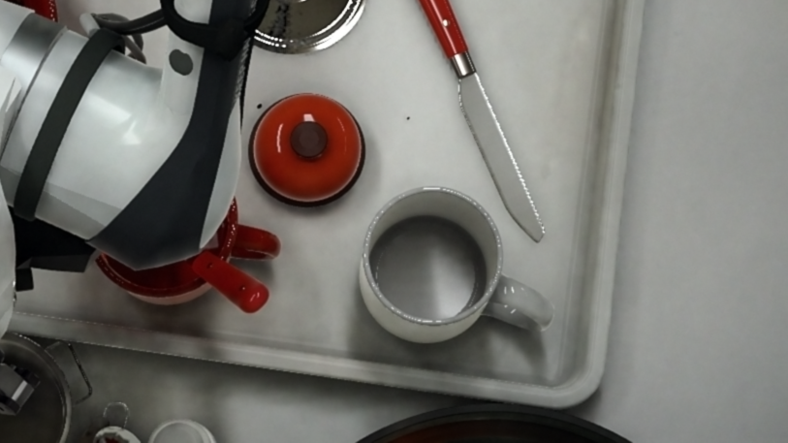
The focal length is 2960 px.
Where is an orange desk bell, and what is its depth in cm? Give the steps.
Location: (310, 138)
Endpoints: (248, 150), (365, 150)
Span in the image = 365 - 248 = 117 px
Real span ~ 7.1 cm
Depth = focal length * real span / span in the image = 2960 * 7.1 / 117 = 179.6 cm
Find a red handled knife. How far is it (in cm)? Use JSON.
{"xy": [505, 165], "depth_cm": 180.6}
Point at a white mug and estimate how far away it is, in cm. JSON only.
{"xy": [425, 287], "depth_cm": 178.8}
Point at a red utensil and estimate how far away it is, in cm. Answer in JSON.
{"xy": [253, 300], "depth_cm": 163.9}
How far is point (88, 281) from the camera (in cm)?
179.5
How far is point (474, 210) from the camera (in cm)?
171.7
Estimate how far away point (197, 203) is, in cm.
148.2
